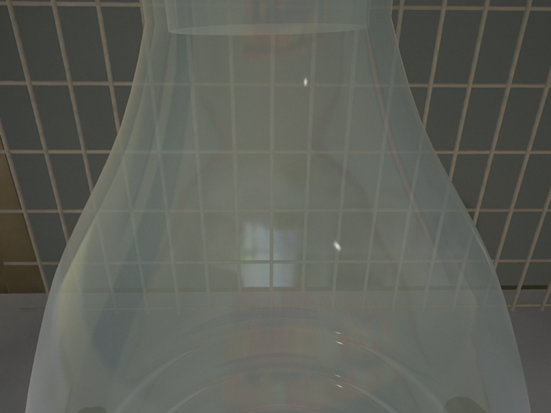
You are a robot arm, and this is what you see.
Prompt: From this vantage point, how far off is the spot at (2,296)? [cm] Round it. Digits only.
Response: 45

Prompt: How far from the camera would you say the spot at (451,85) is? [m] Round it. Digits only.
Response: 0.33

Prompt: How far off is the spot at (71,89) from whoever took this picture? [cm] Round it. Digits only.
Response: 33

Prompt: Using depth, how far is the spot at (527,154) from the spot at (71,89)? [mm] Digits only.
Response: 386

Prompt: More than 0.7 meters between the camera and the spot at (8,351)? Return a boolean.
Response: false

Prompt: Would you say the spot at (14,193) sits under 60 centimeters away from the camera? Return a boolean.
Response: true

